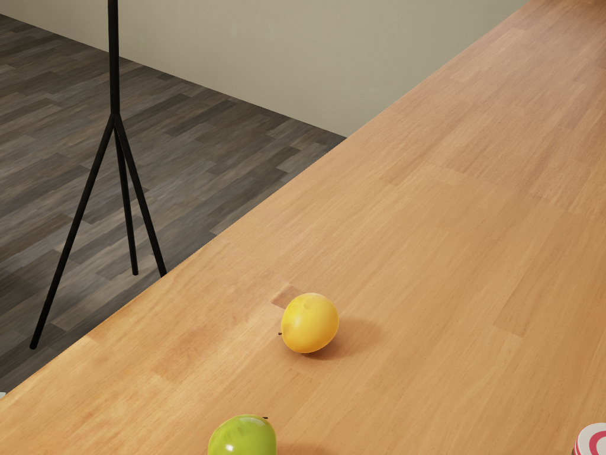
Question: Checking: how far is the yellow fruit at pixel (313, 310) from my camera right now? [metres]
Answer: 1.06 m.

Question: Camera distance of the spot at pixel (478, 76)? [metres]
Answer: 2.00 m.

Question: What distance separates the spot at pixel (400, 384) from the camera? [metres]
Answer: 1.07 m.

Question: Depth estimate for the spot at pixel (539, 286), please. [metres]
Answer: 1.29 m.

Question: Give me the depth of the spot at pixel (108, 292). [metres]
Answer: 2.59 m.

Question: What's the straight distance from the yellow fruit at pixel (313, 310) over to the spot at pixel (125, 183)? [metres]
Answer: 1.36 m.

